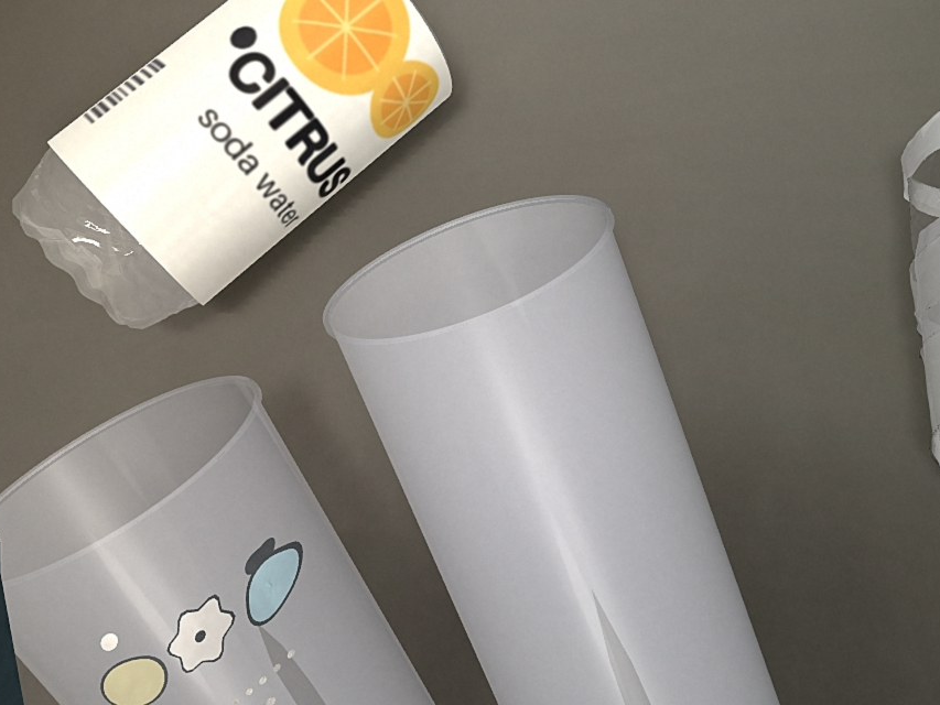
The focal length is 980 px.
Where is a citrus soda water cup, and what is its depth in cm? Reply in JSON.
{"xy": [128, 184], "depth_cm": 25.3}
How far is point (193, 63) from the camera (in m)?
0.26
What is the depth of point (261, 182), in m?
0.27
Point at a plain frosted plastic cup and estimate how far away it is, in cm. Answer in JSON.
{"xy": [601, 494], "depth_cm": 21.3}
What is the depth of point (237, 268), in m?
0.28
